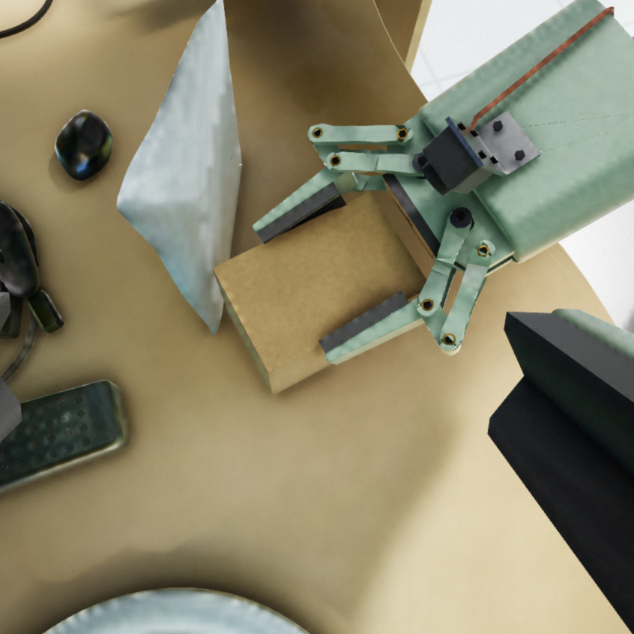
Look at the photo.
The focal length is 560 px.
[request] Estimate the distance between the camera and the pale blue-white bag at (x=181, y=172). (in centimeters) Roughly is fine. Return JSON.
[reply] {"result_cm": 24}
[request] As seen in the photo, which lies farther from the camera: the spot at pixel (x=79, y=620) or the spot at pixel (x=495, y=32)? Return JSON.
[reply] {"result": "spot at pixel (x=495, y=32)"}
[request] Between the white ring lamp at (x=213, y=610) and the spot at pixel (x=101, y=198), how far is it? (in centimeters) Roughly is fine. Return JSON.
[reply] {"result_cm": 28}
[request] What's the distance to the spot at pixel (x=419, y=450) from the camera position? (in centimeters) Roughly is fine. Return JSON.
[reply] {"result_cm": 36}
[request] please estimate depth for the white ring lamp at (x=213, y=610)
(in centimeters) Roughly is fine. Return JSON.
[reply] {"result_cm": 30}
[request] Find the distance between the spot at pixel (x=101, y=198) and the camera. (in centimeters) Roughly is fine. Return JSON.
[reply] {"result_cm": 40}
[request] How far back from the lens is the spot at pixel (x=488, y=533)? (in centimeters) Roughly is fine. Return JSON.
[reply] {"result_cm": 35}
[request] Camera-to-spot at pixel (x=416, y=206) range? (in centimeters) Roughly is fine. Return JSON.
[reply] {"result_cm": 28}
